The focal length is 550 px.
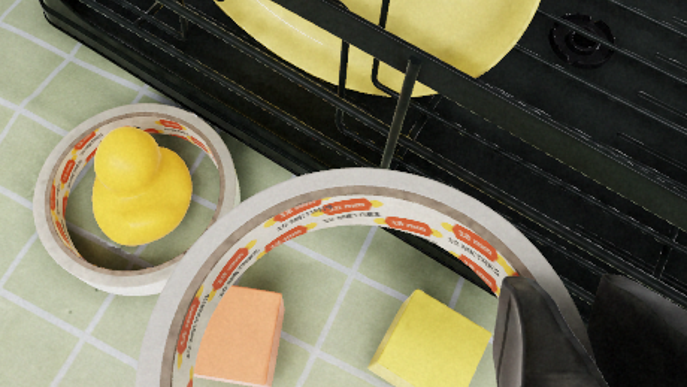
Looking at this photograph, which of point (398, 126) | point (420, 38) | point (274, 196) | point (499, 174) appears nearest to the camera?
point (274, 196)

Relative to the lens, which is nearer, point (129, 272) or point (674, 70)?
point (129, 272)

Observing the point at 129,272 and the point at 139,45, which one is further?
the point at 139,45

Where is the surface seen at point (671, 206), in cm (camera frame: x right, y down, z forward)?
(8.6, 0.3, 14.6)

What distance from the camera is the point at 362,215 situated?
137 millimetres

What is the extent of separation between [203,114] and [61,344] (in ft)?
0.415

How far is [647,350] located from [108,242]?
8.94 inches

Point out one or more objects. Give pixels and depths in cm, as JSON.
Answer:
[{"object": "white tape roll", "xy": [271, 217], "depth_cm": 12.4}, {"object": "yellow block", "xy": [436, 369], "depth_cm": 21.2}, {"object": "yellow toy duck", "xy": [124, 205], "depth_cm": 24.0}, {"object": "black dish rack", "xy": [572, 142], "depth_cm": 14.7}]

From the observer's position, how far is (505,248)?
12.1 centimetres

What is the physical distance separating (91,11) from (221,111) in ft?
0.317

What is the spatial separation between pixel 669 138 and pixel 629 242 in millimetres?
65

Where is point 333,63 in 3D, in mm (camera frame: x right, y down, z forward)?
(-5, -67, 281)

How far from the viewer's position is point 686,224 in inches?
5.86

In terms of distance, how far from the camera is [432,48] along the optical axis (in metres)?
0.249

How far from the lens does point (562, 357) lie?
8.4 centimetres

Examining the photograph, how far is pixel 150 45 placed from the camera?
0.284m

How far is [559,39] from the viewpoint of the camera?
0.999ft

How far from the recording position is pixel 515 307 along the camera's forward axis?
102 millimetres
